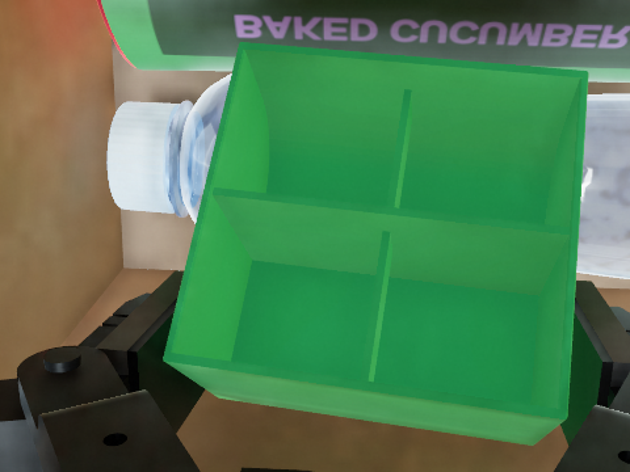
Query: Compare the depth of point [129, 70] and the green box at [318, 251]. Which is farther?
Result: point [129, 70]
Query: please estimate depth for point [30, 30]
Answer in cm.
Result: 20.5 cm
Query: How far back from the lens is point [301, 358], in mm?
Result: 160 mm
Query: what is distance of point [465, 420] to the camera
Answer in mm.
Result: 132 mm
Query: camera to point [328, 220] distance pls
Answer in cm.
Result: 13.9 cm
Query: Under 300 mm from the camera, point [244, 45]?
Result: yes
